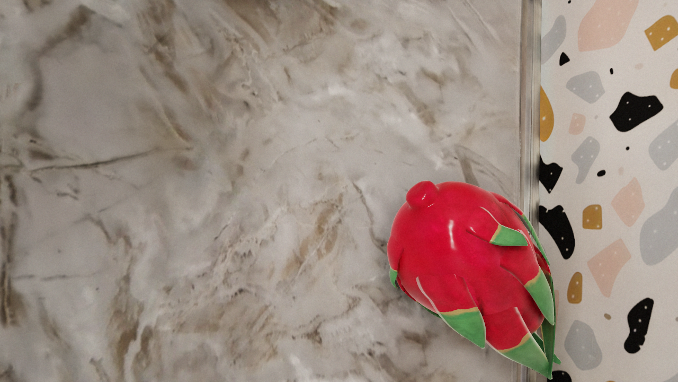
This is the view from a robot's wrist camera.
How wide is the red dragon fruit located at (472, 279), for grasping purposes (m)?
0.119 m
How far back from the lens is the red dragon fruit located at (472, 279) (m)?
0.376 m
